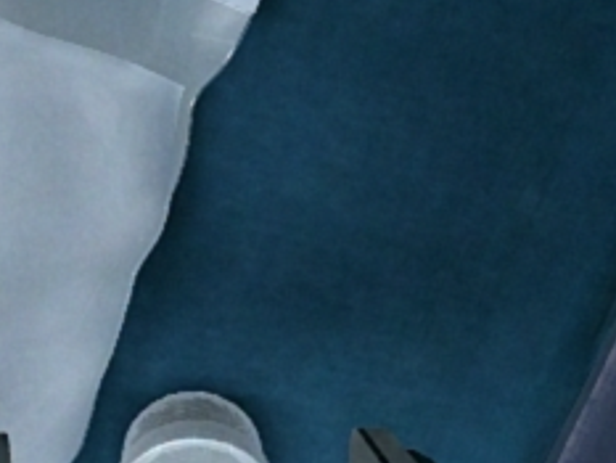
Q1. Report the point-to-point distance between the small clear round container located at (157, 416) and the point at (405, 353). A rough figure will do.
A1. 9 cm

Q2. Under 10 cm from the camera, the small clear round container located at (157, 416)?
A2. no

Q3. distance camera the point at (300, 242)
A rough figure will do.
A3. 24 cm

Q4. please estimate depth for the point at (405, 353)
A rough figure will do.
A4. 25 cm

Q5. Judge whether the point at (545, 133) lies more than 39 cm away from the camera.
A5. no

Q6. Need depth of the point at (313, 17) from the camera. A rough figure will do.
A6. 23 cm

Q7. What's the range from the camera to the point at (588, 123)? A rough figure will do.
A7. 25 cm

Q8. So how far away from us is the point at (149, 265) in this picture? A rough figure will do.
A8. 23 cm

